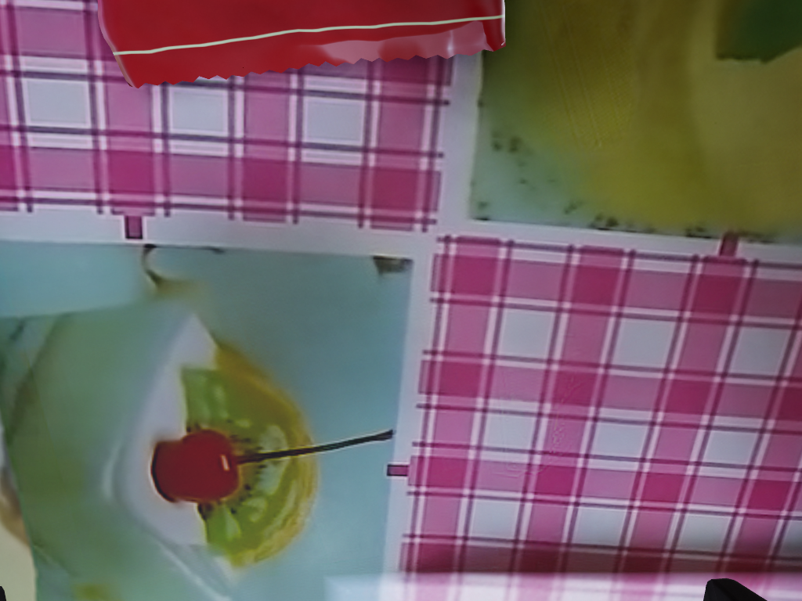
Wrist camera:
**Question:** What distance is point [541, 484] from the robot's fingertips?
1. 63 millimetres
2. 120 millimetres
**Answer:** 2

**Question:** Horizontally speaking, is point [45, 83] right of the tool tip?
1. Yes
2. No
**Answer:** 2

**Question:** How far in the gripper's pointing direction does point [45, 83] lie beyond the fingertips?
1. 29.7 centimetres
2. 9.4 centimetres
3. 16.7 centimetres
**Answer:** 2

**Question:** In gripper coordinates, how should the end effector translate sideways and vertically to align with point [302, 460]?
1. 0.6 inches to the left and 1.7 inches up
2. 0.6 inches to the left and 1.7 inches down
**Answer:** 2

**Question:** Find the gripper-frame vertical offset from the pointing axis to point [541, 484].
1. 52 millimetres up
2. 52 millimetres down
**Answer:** 2

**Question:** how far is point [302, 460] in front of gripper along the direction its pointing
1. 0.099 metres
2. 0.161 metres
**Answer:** 1

